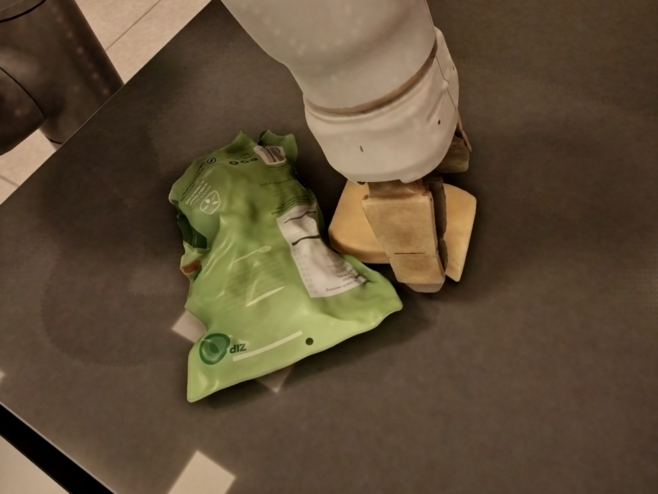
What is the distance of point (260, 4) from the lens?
0.710ft

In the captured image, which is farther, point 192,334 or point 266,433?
point 192,334

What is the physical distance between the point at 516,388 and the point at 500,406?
0.017 m

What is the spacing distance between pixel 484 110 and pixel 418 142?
0.240 metres

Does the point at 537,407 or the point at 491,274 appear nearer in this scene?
the point at 537,407

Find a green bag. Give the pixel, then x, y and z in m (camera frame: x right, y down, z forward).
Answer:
[224,199], at (-0.078, -0.035, 0.396)

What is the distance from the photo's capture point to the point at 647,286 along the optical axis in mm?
395

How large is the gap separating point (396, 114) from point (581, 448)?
24.7 centimetres

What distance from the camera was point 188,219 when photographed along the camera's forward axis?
423 millimetres

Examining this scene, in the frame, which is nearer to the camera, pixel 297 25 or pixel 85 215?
pixel 297 25

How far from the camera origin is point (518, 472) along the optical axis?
34.1 centimetres

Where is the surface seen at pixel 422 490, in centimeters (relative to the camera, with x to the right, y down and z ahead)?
(6.0, 15.6, 34.2)

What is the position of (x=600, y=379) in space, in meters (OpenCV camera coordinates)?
(0.186, 0.091, 0.365)

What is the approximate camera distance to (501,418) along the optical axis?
359mm

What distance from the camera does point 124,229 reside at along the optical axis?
0.474 m

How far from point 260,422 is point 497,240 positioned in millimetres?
230

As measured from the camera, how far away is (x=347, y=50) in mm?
240

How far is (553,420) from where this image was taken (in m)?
0.355
